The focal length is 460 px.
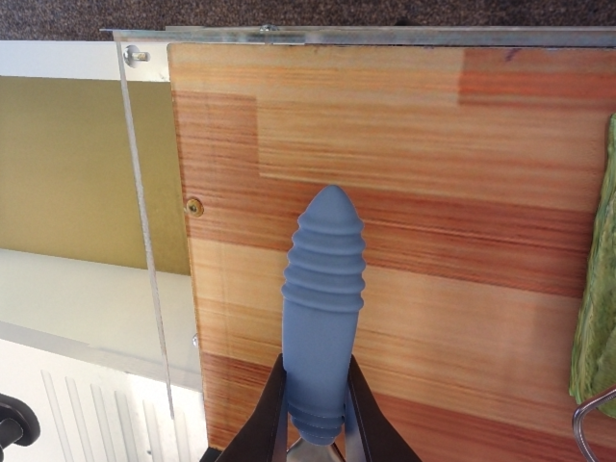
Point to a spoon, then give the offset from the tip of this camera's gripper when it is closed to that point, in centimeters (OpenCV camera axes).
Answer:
(319, 420), offset (0.0, 1.2, -0.8)

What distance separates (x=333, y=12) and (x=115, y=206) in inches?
17.76

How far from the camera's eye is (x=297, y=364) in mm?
128

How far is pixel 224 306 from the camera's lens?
7.94 inches

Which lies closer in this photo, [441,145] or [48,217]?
[441,145]

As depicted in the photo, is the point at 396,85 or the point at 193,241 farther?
the point at 193,241

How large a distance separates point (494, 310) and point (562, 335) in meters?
0.023

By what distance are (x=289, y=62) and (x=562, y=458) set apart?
0.178m

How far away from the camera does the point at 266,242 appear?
182 millimetres

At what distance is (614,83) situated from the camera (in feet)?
0.412

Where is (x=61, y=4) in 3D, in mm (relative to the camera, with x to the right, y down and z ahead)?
(-416, -382, 768)

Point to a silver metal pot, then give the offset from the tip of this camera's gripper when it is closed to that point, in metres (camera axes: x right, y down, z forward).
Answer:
[577, 429], offset (0.071, 0.011, -0.017)

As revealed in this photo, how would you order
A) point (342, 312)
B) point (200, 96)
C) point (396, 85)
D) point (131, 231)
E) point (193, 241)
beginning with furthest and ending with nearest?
point (131, 231), point (193, 241), point (200, 96), point (396, 85), point (342, 312)

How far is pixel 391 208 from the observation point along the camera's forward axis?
0.160m

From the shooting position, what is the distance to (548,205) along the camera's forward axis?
0.143 meters

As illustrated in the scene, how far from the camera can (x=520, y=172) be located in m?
0.142

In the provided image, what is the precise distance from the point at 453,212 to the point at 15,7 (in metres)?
0.939

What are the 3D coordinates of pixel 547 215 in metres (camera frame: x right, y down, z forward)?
(0.075, -0.005, 0.144)

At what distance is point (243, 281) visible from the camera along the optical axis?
19.3 centimetres
